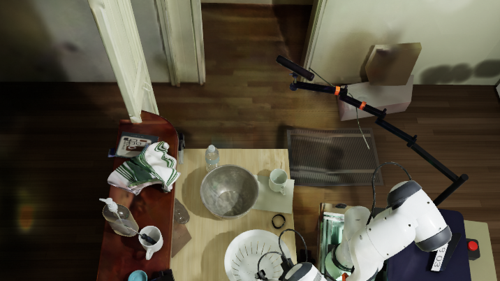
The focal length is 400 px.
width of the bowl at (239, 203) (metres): 0.25
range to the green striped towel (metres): 1.57
